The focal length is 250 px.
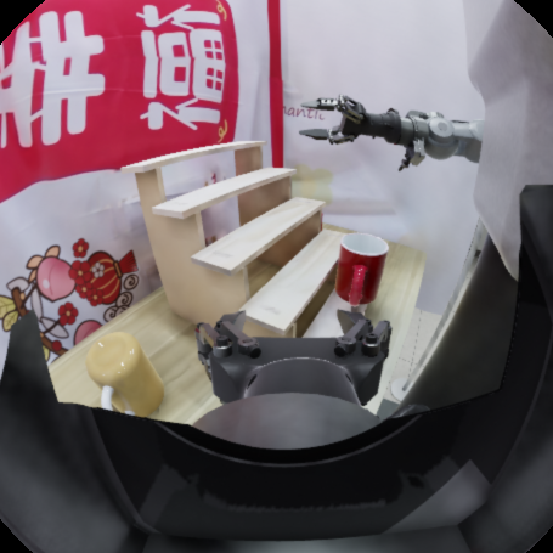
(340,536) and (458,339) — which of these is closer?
(340,536)

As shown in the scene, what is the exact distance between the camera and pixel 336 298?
0.420m

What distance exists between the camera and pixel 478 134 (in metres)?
0.336

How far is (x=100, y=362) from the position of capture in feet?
0.792

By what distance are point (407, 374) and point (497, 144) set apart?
126.0 cm

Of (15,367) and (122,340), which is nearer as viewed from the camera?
(15,367)

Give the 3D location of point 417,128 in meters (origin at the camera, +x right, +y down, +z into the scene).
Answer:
(0.275, -0.293, 0.383)

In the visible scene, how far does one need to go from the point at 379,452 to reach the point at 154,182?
36.8cm

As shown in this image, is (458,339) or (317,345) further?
(458,339)

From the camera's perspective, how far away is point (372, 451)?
0.51 inches

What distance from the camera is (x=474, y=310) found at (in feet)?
0.673

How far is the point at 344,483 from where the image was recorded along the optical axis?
0.043 ft

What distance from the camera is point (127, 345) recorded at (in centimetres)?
26.5

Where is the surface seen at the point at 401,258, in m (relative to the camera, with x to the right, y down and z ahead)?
(0.341, -0.051, 0.629)

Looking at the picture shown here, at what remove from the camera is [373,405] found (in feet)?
0.979

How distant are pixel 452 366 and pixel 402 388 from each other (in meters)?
0.994

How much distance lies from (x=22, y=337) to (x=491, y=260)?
28.0 cm
